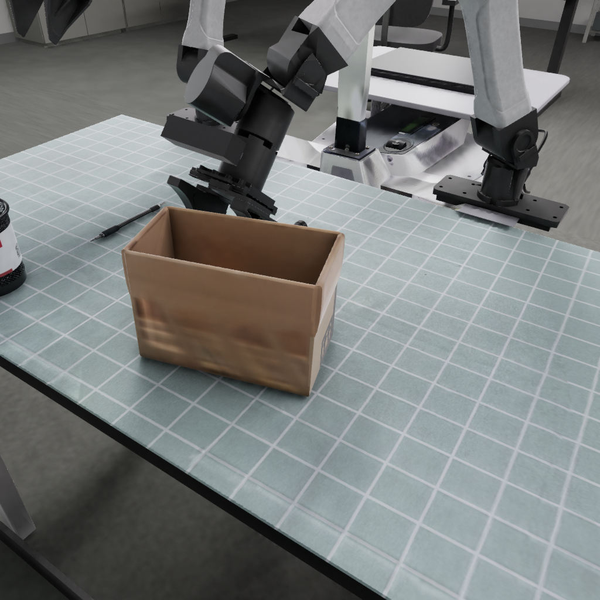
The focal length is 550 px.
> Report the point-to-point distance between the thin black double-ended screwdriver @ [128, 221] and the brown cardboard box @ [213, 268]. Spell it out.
Three hundred seventy-eight millimetres.
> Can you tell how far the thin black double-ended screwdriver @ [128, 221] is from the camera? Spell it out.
Eight hundred eleven millimetres.
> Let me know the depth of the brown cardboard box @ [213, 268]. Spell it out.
Four hundred eighty-eight millimetres.
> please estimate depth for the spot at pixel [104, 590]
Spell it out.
One thousand one hundred twenty-four millimetres.
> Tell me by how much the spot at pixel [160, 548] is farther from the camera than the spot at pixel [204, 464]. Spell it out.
Seven hundred eighteen millimetres.
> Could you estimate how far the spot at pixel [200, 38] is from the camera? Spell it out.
One thousand fourteen millimetres.
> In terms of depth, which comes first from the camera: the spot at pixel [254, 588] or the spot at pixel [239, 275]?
The spot at pixel [239, 275].
